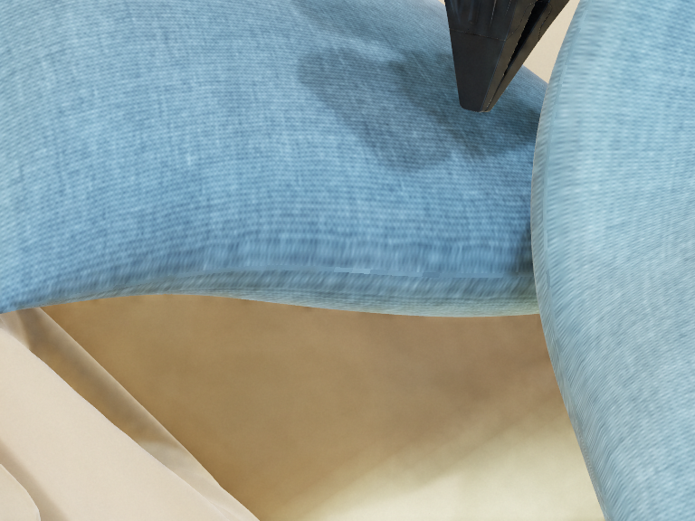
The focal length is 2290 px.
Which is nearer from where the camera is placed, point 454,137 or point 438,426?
point 454,137

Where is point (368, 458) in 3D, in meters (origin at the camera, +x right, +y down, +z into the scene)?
(0.010, 0.095, 1.098)

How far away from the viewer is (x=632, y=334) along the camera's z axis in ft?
2.66

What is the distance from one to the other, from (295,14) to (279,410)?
8.60 inches

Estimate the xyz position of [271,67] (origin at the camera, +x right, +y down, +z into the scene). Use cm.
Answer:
(-3.2, -8.1, 96.0)

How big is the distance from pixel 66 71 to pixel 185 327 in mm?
291

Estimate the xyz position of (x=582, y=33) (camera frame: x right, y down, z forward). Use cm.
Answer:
(9.1, -8.8, 88.8)

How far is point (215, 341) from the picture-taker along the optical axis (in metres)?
1.16

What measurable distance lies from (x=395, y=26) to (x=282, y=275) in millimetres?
166

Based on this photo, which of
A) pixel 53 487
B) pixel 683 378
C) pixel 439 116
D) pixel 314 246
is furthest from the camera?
pixel 439 116

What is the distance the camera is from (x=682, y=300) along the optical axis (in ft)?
2.67

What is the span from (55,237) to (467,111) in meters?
0.24

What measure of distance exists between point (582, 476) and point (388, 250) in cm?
19.1

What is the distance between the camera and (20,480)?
670mm

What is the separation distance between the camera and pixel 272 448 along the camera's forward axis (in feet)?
3.63

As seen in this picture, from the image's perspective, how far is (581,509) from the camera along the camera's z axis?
1.07 metres

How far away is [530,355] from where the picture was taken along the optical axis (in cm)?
113.7

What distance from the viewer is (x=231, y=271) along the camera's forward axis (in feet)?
3.02

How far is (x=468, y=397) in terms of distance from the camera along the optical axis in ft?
3.67

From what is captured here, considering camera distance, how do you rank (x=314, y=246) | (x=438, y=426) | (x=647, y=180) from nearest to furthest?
1. (x=647, y=180)
2. (x=314, y=246)
3. (x=438, y=426)

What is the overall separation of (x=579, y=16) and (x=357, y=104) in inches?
4.76

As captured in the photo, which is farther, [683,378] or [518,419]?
[518,419]

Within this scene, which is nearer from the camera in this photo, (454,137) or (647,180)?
(647,180)
